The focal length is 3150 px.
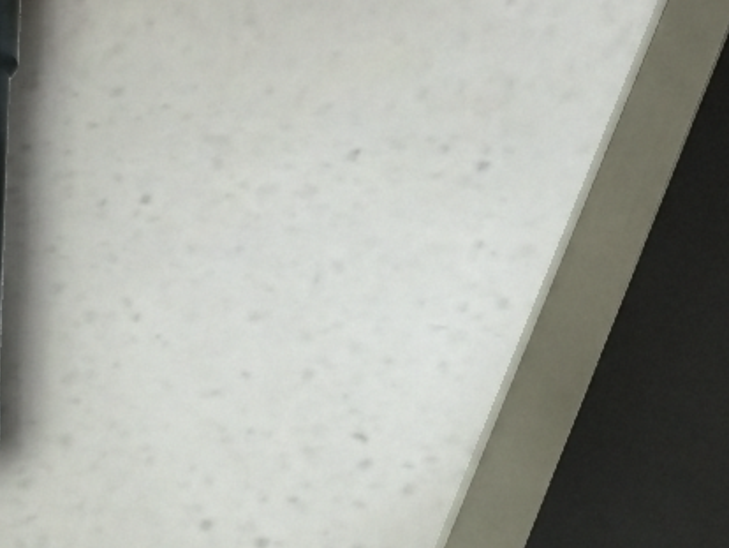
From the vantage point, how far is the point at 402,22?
78.2 centimetres

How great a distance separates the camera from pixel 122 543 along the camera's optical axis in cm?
73.3

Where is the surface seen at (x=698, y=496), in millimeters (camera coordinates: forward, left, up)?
(854, -90, -60)

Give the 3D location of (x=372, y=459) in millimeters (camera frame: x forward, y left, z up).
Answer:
(719, -2, -42)

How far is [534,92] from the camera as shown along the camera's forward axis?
0.76 metres

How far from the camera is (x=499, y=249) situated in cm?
73.5

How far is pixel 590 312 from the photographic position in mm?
747

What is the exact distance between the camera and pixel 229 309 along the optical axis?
756 mm

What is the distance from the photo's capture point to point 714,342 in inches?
33.35

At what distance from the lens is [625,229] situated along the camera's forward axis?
2.482 ft

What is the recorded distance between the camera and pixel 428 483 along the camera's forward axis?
2.328 ft
